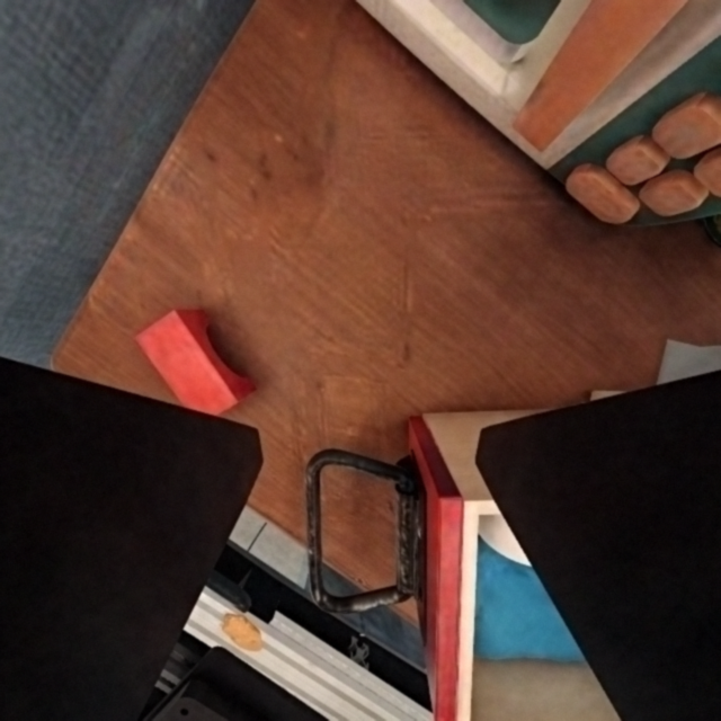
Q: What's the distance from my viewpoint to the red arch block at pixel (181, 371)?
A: About 15.9 centimetres.
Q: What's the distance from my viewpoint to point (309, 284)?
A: About 17.6 centimetres.
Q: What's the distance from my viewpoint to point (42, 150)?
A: About 17.1 centimetres.
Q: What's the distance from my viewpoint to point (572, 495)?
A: About 4.5 centimetres.
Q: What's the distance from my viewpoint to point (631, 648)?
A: About 3.6 centimetres.
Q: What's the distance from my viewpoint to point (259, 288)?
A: About 17.7 centimetres.
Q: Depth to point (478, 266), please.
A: Looks like 17.0 centimetres.
